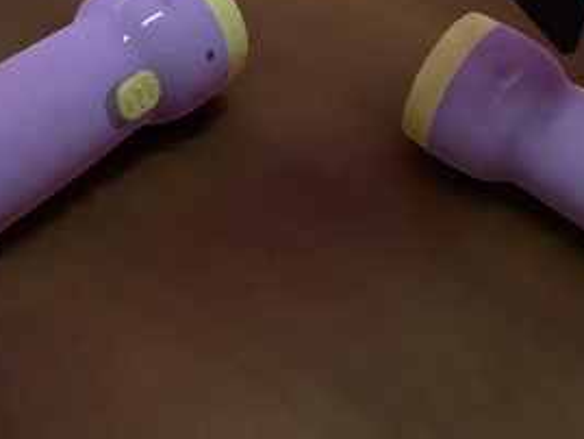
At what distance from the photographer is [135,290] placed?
1.080 feet

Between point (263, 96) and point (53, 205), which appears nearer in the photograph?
point (53, 205)

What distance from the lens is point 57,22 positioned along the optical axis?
0.408m

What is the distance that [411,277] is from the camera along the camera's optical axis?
1.122ft

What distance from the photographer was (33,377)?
306 millimetres

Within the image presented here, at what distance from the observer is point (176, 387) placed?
0.308m

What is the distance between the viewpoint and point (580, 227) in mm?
363

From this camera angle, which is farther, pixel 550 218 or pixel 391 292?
pixel 550 218

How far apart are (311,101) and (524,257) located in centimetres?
8.9

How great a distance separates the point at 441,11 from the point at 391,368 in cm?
16.7

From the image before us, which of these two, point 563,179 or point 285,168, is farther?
point 285,168

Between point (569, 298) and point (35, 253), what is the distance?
14.8 cm

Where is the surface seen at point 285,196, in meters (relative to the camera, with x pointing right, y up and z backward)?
(-0.002, 0.007, -0.360)

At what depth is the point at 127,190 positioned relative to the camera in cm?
35.6

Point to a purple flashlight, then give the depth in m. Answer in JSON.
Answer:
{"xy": [565, 146], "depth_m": 0.339}

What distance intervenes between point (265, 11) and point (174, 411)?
172 millimetres

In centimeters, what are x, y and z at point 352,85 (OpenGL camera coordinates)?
(2.0, 4.4, -40.1)

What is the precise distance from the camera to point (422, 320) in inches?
13.03
